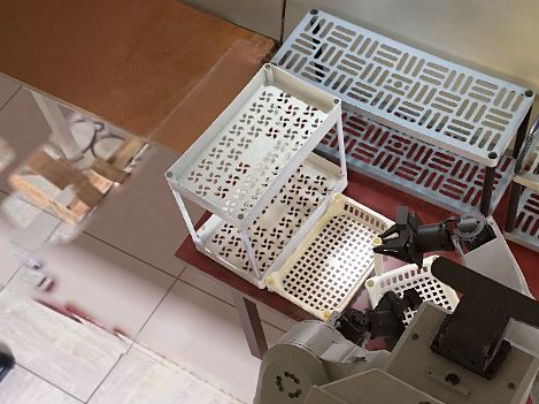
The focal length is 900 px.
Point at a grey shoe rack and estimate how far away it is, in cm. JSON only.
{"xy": [315, 14], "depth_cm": 212.5}
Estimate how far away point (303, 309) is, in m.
2.04
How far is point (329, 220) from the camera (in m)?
2.19
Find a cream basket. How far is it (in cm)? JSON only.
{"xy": [278, 279], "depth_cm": 210.5}
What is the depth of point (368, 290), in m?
2.03
